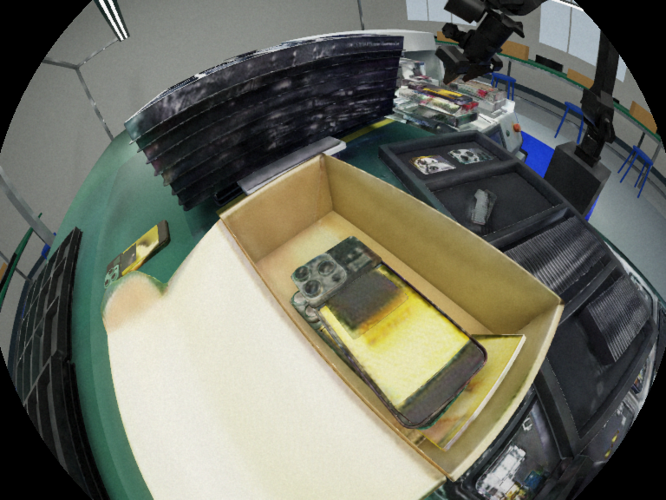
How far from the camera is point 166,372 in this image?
0.13m

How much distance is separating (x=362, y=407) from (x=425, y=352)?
0.186 ft

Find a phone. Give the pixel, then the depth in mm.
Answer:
(375, 305), 163 mm

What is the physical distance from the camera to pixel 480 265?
0.479 ft

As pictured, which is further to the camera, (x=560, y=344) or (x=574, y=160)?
(x=574, y=160)

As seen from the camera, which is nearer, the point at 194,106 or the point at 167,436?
the point at 167,436

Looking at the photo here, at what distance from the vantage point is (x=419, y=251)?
19.8cm

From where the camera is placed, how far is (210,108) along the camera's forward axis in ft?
0.63

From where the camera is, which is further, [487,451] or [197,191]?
[197,191]

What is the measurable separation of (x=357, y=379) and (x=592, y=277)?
0.29 meters

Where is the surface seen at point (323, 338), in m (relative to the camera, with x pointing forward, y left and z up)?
(0.176, 0.008, -0.068)

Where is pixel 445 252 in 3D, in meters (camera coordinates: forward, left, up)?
(0.171, -0.087, -0.002)

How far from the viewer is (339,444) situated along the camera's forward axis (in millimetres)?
87

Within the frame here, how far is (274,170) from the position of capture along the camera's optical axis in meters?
0.32

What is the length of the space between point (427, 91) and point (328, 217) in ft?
1.43

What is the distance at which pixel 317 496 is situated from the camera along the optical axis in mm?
72

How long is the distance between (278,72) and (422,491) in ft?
1.14

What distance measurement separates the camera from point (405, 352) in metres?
0.13
